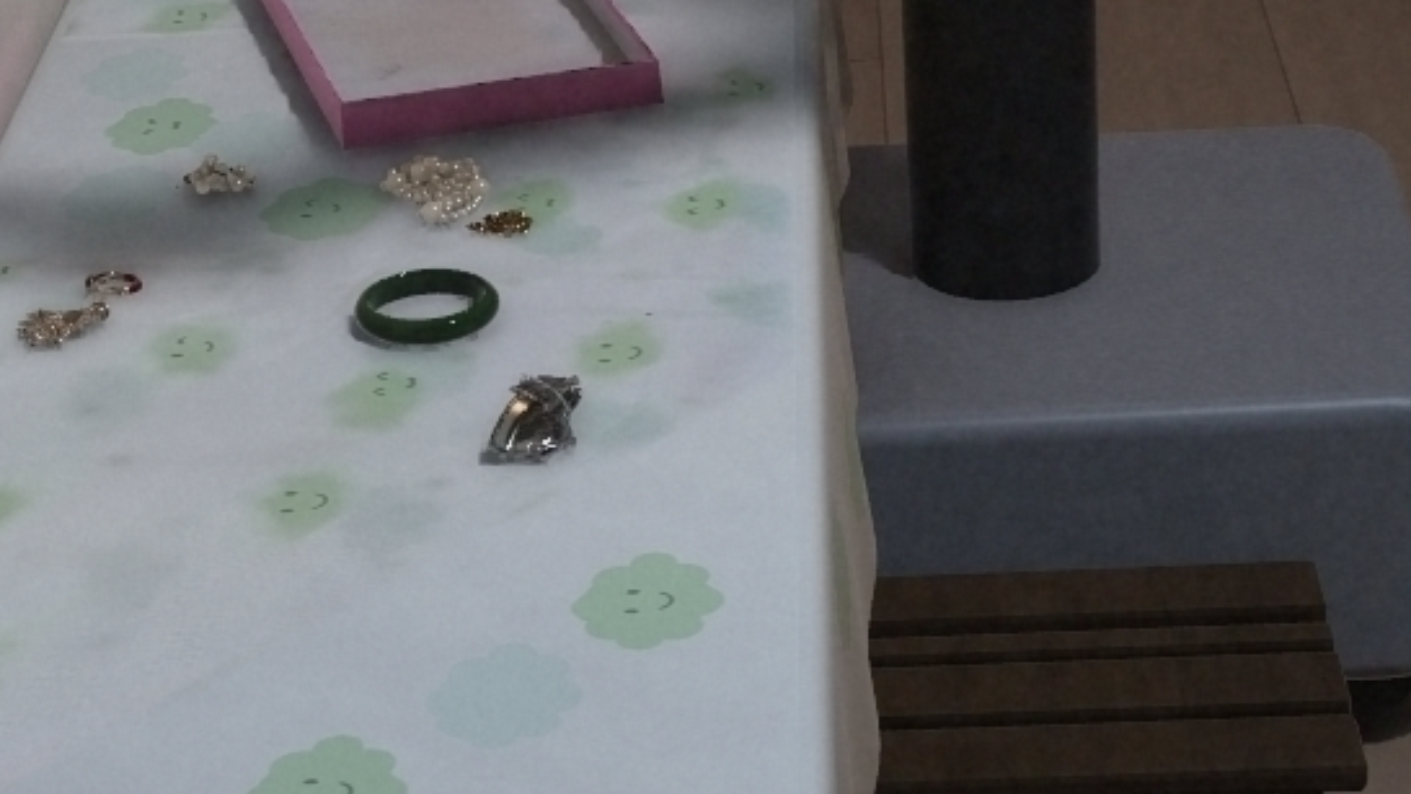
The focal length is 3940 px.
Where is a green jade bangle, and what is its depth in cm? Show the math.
Pixel: (412, 280)
Edge pixels: (354, 307), (498, 307)
Size in the image = 498 - 354 = 144 px
Real size ≈ 7.6 cm
Distance from the camera = focal length × real size / size in the image = 3940 × 7.6 / 144 = 207.9 cm
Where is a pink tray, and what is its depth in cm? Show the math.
Pixel: (414, 73)
Edge pixels: (287, 47), (611, 0)
Size in the image = √((611 - 287)² + (47 - 0)²) = 327 px
Real size ≈ 20.2 cm
Distance from the camera = focal length × real size / size in the image = 3940 × 20.2 / 327 = 243.4 cm
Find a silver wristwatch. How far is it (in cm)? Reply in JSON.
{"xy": [538, 435], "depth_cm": 191.7}
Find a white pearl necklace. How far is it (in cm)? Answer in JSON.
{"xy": [419, 171], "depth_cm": 223.4}
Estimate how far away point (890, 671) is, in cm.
238.0
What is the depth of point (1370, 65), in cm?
373.0
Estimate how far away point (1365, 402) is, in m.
2.495
